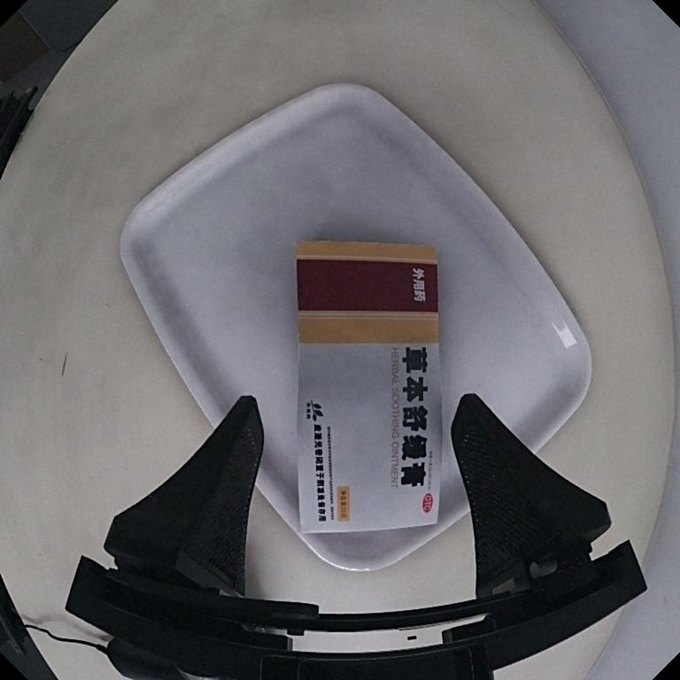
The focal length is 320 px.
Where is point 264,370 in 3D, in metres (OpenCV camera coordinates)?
(-0.039, 0.016, 0.159)

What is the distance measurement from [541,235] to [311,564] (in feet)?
0.810

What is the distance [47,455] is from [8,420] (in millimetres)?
65

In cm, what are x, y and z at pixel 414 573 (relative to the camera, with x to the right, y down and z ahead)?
(4.5, 13.9, 15.1)

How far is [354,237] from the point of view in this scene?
165 mm

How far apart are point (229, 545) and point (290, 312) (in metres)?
0.113

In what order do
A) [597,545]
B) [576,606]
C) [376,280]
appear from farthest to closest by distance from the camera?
[597,545] → [376,280] → [576,606]

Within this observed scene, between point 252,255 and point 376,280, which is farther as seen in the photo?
point 252,255

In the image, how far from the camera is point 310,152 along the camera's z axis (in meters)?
0.171

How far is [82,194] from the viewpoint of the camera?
17.6cm

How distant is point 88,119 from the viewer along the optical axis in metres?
0.186

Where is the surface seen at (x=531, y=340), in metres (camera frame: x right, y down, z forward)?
(0.109, 0.000, 0.158)

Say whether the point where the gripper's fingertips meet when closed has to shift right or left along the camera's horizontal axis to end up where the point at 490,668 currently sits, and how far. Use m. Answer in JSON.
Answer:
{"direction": "right", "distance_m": 0.018}

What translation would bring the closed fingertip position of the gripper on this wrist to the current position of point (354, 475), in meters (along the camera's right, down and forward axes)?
(-0.002, 0.025, 0.000)

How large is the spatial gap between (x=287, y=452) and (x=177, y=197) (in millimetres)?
165

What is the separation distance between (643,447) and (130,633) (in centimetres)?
30.4

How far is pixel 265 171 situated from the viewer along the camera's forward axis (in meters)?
0.170

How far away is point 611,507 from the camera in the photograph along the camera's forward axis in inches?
5.94

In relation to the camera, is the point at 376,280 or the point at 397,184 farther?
the point at 397,184

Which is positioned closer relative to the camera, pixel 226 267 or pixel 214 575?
pixel 214 575

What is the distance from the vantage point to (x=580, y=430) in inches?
6.20

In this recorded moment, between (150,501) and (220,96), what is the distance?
0.856 feet

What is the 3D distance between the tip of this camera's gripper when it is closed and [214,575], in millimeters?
77

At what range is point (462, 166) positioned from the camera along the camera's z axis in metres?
0.174

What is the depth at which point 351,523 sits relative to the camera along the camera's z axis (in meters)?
0.117

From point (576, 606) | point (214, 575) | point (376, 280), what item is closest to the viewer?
point (576, 606)

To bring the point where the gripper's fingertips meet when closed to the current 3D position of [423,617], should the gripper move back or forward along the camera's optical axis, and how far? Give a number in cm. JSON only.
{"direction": "back", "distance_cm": 6.4}
